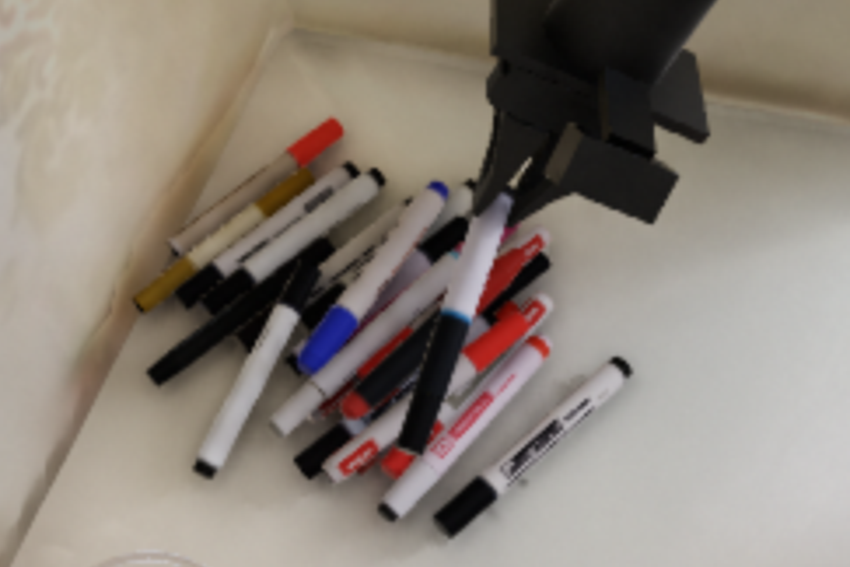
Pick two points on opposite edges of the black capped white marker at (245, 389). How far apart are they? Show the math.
Physical size ≈ 11.0 cm
Opposite edges: (200, 475), (289, 308)
Apparent size = √((289 − 200)² + (475 − 308)²) = 189 px
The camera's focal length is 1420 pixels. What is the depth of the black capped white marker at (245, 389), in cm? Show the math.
Distance = focal length × physical size / apparent size = 1420 × 11.0 / 189 = 82.6 cm
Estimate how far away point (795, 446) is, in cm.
75.2
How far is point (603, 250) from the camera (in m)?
0.833
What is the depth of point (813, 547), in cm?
72.4
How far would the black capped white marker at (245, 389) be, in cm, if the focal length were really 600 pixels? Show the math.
Distance = focal length × physical size / apparent size = 600 × 11.0 / 189 = 34.9 cm
